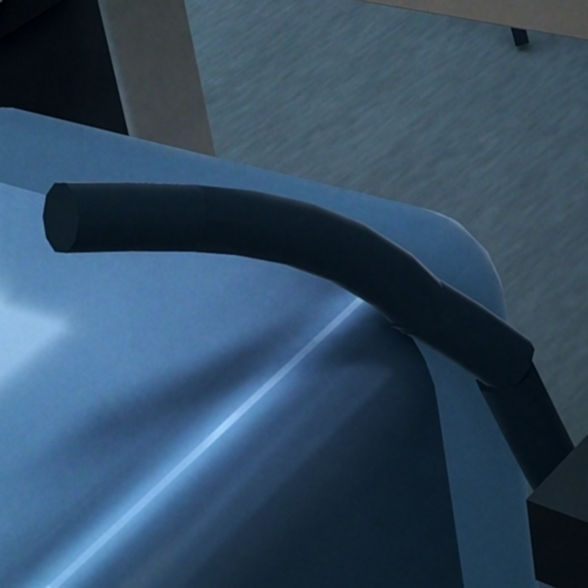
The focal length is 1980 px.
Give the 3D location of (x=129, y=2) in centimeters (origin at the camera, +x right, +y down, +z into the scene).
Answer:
(-11.2, -19.9, 134.9)

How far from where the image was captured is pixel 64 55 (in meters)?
0.78

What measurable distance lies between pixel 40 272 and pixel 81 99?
0.27 metres

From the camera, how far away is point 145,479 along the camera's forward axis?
1.479 ft

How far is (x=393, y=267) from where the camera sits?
1.562ft

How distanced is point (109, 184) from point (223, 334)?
0.07 meters

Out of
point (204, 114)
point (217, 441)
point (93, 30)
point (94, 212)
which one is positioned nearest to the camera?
point (94, 212)

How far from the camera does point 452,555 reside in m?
0.54

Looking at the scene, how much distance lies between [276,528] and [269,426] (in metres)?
0.02

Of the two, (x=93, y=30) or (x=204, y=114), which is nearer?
(x=93, y=30)

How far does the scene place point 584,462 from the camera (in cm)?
44.2

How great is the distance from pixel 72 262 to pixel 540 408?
0.428 ft

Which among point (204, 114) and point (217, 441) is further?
point (204, 114)

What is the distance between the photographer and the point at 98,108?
0.80 m

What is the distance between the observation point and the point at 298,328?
1.609 feet

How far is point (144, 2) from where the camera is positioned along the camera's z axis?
1.36 metres

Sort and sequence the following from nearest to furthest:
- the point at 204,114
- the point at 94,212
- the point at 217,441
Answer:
the point at 94,212, the point at 217,441, the point at 204,114

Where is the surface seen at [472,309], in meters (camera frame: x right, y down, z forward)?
(0.044, 0.004, 0.492)

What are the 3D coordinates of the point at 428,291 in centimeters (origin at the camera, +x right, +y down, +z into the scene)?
(3.3, -0.1, 48.3)

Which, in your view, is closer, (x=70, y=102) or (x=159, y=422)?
(x=159, y=422)

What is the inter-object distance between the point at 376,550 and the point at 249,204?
0.10 m

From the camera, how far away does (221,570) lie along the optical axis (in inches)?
17.73

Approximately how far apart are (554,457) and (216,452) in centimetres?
10.2
